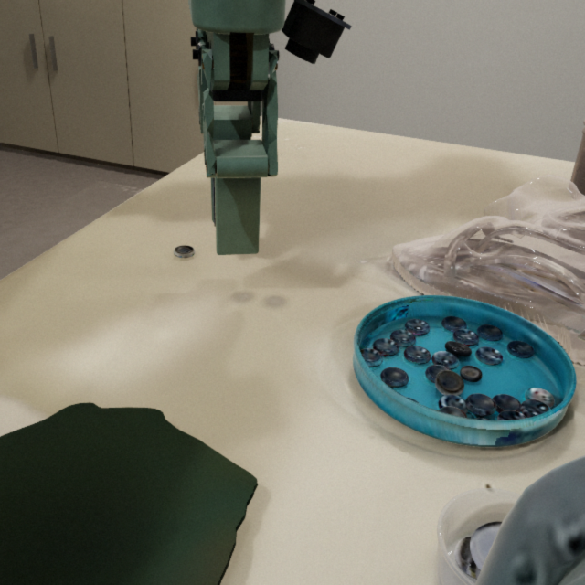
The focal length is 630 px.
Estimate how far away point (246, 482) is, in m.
0.223
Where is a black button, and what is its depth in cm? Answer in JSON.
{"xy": [450, 382], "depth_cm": 28.9}
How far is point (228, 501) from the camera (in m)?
0.216
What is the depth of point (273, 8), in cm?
26.2
